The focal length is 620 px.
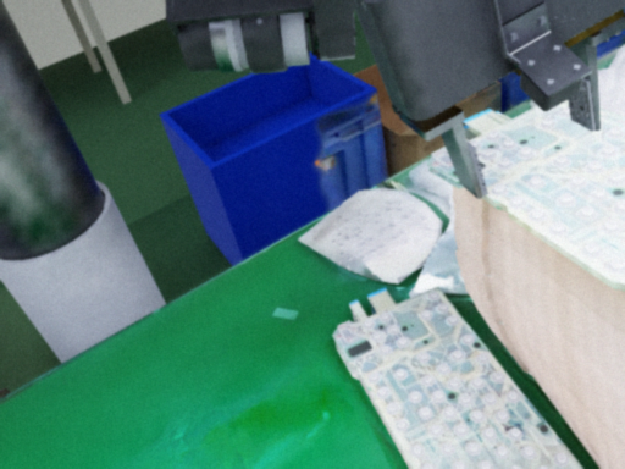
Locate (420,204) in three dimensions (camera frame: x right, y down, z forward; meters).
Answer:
(0.137, -0.038, 0.786)

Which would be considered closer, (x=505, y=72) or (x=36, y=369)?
(x=505, y=72)

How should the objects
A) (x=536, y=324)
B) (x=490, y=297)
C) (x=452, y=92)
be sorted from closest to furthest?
(x=452, y=92) → (x=536, y=324) → (x=490, y=297)

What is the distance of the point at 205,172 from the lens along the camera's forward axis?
5.233 ft

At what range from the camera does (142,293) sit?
2.949ft

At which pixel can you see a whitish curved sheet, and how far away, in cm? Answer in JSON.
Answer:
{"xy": [355, 220], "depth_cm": 77.8}

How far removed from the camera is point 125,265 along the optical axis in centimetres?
85.7

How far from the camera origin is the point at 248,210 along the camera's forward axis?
164.6 centimetres

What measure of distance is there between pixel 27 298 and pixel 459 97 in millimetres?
674

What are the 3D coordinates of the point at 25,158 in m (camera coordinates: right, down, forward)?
(-0.327, -0.087, 0.704)

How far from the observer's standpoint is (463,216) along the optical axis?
1.752 ft

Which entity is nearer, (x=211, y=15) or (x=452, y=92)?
(x=452, y=92)

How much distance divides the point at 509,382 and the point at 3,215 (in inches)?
23.21

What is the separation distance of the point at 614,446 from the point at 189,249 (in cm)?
170.0

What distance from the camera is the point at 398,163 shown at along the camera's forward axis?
1.865m

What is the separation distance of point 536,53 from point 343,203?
502mm

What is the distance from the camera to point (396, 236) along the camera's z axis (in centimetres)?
74.5

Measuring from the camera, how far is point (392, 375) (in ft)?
1.959
